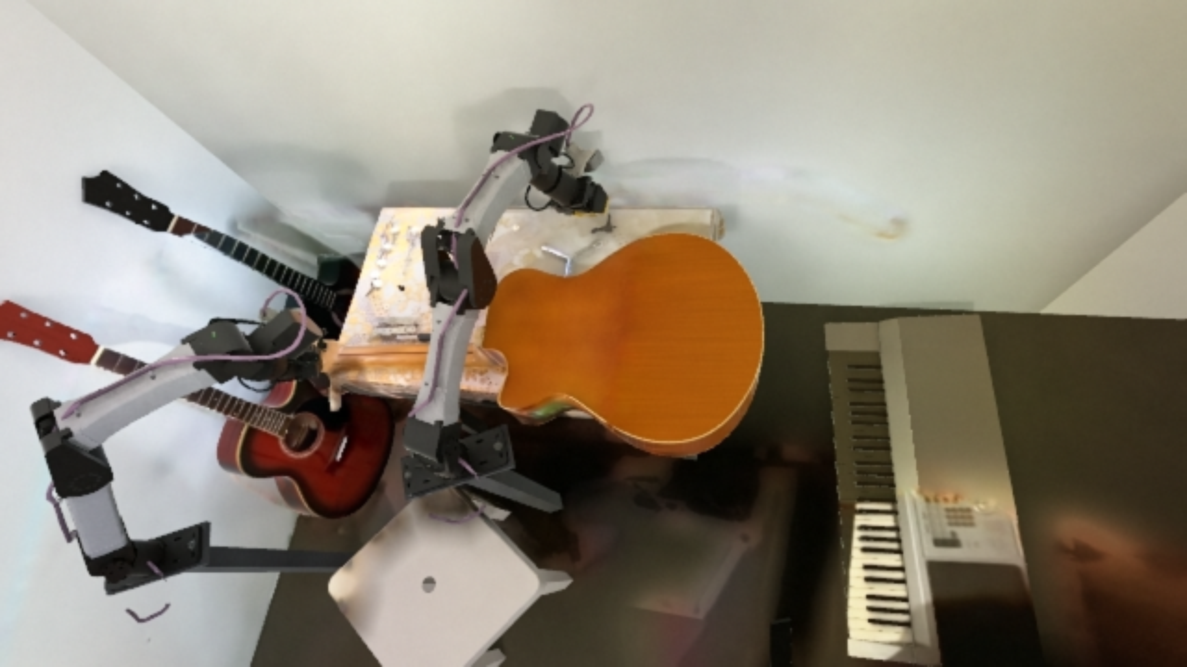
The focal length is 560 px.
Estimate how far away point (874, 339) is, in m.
1.576
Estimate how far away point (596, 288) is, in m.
0.969
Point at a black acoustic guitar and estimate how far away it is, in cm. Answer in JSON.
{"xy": [336, 276], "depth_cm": 162.1}
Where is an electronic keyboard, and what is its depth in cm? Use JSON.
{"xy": [898, 495], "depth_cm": 140.9}
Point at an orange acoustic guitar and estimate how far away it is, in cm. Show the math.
Location: (677, 319)
Endpoints: (599, 422), (642, 237)
Apparent span = sqrt((642 - 599)**2 + (422 - 237)**2) = 190 px
Real span ~ 33.2 cm
Distance from the camera = focal length * real span / apparent span = 560 * 33.2 / 190 = 97.9 cm
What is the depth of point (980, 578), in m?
1.277
